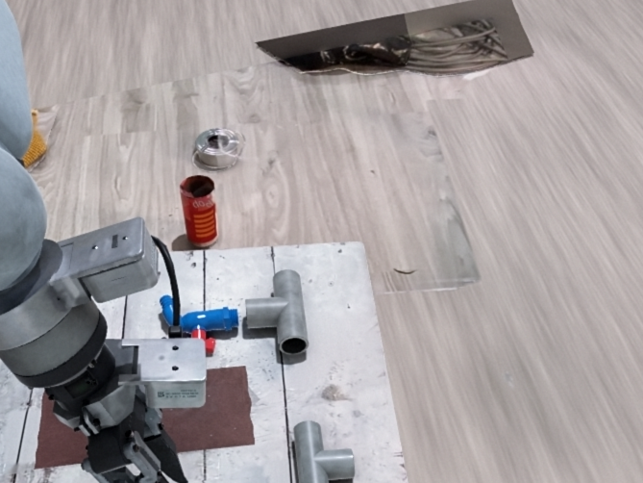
- The blue tap at [223, 319] to the spot at [177, 228], how far?
- approximately 1.8 feet
- What is the depth value of the red hollow cylinder at [198, 208]?
- approximately 4.1 feet
- Which is nearer to the camera, would you say: the grey tee fitting at [278, 306] or the silver short cylinder at [218, 143]?
- the grey tee fitting
- What depth does the camera see the spot at [558, 181] at?
- approximately 4.8 feet
- Say which is more distant from the camera: the blue tap at [223, 319] or the spot at [435, 382].
- the spot at [435, 382]
- Does the spot at [314, 339] lie beyond 2 feet of the camera?
- yes
- Work out whether the spot at [221, 415] or the spot at [256, 1] is the more distant one.
- the spot at [256, 1]
- Which of the spot at [302, 117] and the spot at [177, 228] is at the greater distance from the camera?
- the spot at [302, 117]
